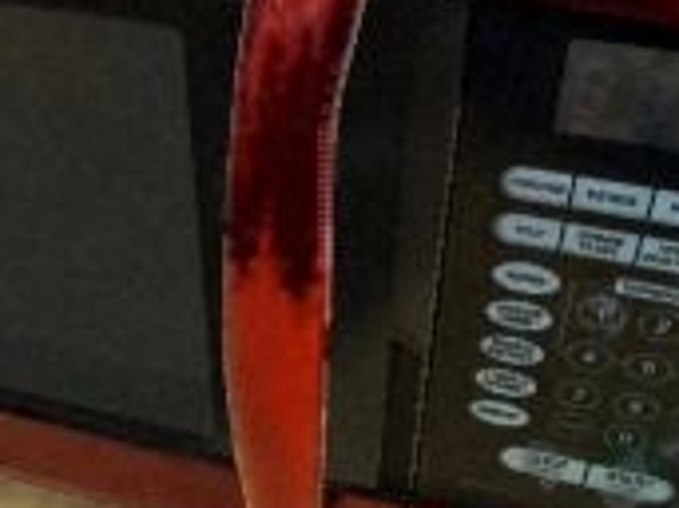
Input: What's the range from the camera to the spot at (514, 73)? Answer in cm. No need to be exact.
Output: 18 centimetres.
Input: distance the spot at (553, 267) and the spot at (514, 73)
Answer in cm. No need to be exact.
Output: 6 centimetres.
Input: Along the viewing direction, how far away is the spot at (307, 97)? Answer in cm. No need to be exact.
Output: 16 centimetres.
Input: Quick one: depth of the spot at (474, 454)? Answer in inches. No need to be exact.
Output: 11 inches.
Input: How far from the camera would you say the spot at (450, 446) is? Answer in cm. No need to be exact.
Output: 27 centimetres.
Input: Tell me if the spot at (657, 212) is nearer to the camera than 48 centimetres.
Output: Yes.
